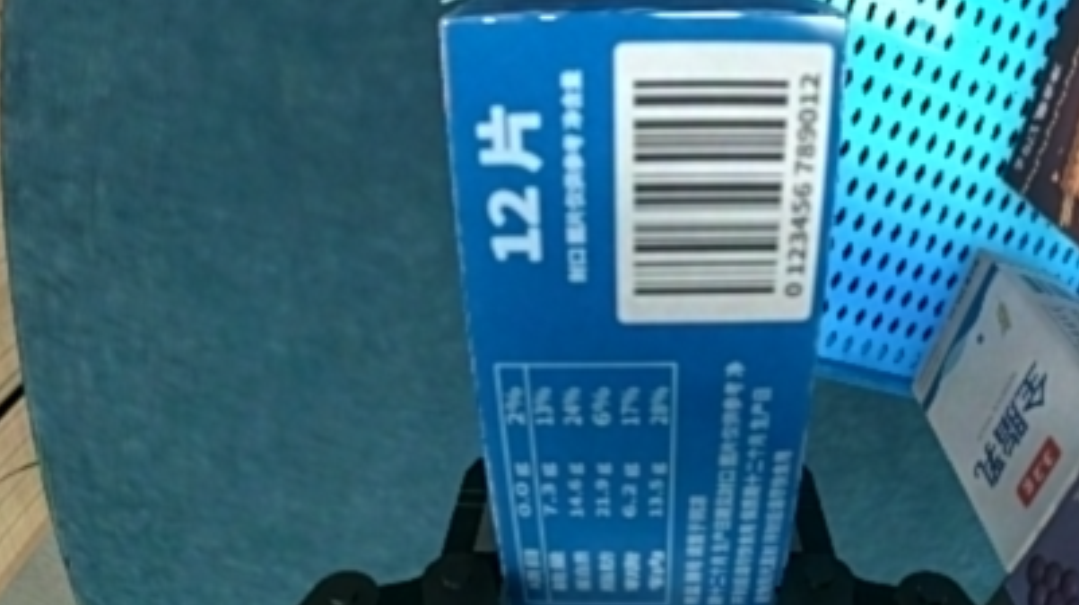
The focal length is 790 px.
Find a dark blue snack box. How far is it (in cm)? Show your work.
Pixel: (679, 246)
Endpoints: (468, 344), (817, 344)
Span in the image = 817 - 468 = 349 px
Real span ≈ 4.7 cm
Distance from the camera = focal length × real span / span in the image = 790 × 4.7 / 349 = 10.6 cm
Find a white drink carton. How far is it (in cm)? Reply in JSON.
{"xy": [1018, 423], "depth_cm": 22.3}
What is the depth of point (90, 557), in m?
0.505
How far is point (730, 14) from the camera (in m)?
0.086
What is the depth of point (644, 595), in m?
0.126
